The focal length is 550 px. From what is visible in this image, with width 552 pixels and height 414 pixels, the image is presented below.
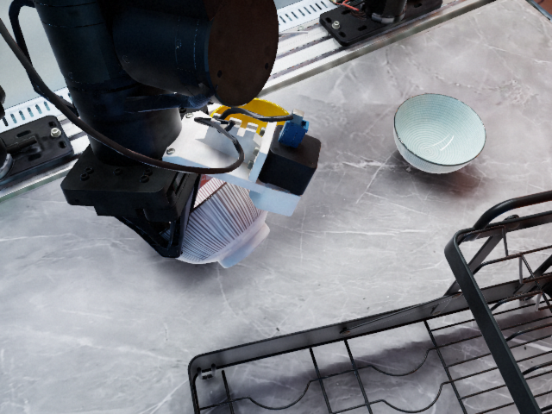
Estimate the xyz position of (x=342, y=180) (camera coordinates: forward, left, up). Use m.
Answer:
(0.692, -0.085, 0.033)

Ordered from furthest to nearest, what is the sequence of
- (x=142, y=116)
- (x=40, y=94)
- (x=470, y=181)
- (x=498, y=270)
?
(x=470, y=181)
(x=498, y=270)
(x=40, y=94)
(x=142, y=116)

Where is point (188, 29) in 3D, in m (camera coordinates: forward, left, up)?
(0.234, 0.037, 0.076)

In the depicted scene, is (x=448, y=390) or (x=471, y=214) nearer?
(x=448, y=390)

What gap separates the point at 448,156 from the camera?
704mm

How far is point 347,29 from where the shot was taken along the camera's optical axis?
82.3 cm

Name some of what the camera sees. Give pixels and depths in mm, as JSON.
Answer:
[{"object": "light green ceramic bowl", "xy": [447, 123], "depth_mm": 717}, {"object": "black dish rack", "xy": [511, 290], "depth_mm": 574}]

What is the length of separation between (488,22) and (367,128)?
320mm

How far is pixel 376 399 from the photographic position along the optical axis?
553mm

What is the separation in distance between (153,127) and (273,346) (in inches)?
10.93

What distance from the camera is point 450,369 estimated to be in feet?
1.886

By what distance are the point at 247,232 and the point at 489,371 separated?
331mm

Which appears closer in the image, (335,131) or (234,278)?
(234,278)

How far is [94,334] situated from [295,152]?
1.155 feet

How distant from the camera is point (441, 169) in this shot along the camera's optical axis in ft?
2.144

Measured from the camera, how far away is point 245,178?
1.098 feet

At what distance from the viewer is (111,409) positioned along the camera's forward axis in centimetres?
53.1

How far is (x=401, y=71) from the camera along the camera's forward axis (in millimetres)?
803
